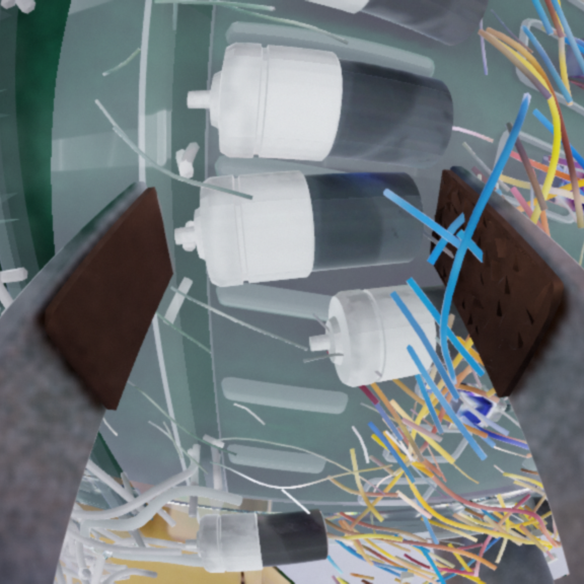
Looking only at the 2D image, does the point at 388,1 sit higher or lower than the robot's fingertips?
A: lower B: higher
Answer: B
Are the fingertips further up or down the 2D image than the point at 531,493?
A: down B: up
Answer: B
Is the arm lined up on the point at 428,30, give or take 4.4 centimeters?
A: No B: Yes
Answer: A
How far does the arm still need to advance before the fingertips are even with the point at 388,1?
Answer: 0.8 centimeters
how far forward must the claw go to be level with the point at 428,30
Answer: 1.4 centimeters
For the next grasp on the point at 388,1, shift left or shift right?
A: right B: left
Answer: A
